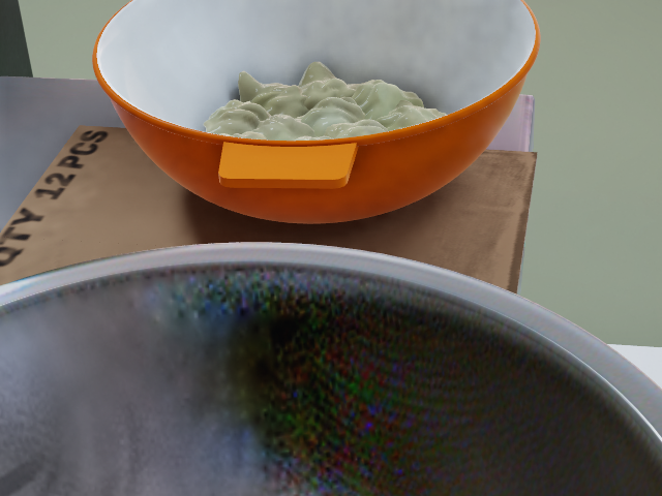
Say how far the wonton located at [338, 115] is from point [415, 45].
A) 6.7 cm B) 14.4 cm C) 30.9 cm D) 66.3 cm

A

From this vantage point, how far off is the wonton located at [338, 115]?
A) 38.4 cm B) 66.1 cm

B

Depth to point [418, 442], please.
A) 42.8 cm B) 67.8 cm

A

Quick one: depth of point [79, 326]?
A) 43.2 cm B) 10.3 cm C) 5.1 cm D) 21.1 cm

A

